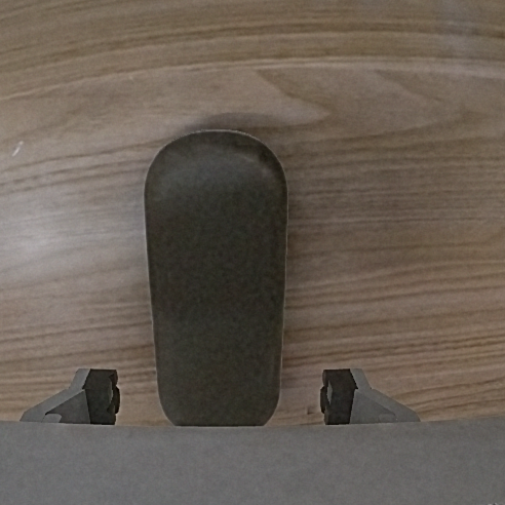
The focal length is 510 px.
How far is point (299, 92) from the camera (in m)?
0.22
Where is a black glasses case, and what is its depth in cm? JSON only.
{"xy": [232, 373], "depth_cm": 24.5}
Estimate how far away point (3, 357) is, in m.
0.28
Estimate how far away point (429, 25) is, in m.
0.20
